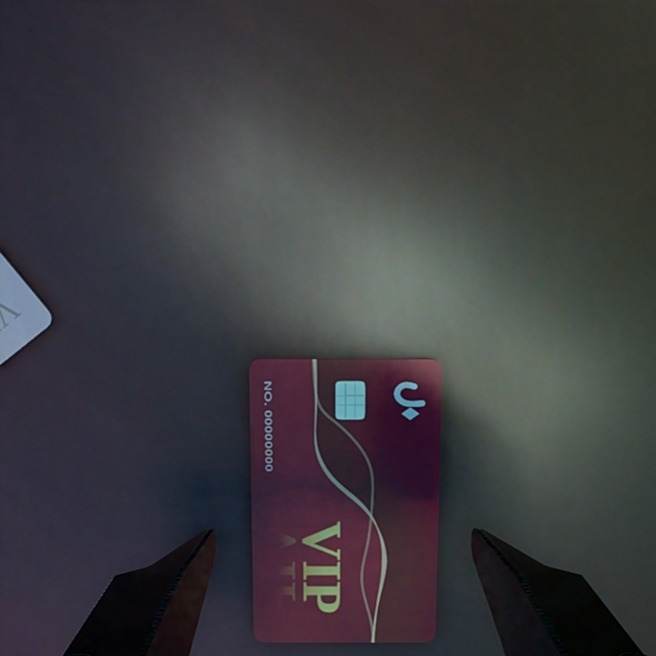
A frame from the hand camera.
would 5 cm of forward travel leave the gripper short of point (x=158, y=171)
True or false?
False.
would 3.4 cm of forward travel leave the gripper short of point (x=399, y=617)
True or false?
False.
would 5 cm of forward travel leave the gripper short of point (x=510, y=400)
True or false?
False.
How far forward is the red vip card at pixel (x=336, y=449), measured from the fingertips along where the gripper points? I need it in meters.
0.02
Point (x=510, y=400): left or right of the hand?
right
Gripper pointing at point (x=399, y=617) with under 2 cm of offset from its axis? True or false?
False.
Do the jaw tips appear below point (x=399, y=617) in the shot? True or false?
False.
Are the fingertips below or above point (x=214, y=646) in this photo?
Above.
